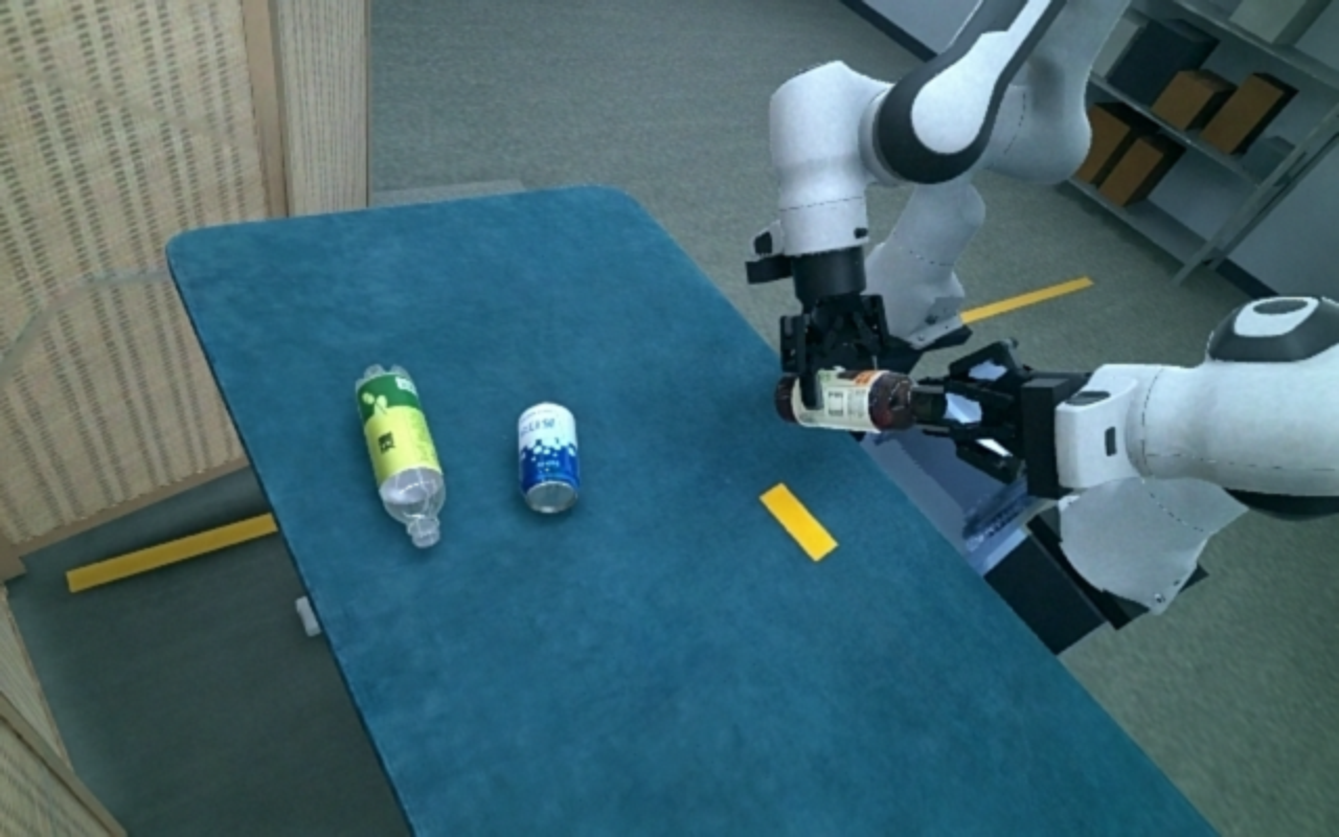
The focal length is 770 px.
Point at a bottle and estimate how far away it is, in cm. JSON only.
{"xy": [392, 404], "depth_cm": 81.3}
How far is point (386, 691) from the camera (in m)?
0.679
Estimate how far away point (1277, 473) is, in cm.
51.0
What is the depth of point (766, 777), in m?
0.755
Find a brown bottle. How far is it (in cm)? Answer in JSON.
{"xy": [867, 398], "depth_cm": 77.9}
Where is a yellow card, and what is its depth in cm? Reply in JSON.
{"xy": [789, 505], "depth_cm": 96.4}
